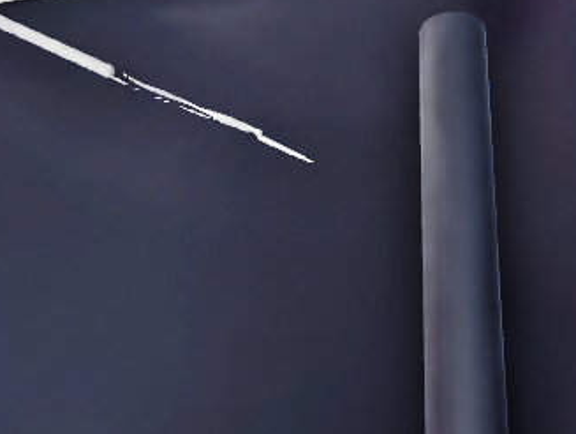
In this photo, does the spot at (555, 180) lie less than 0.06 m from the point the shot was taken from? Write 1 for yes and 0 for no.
0
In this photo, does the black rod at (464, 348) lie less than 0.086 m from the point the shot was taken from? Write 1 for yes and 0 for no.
0
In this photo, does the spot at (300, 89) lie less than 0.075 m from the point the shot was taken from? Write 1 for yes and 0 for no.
0
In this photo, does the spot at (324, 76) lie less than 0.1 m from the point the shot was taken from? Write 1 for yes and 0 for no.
0
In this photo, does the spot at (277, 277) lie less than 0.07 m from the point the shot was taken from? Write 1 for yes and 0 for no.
0
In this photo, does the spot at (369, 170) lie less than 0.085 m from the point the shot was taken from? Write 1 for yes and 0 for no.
0
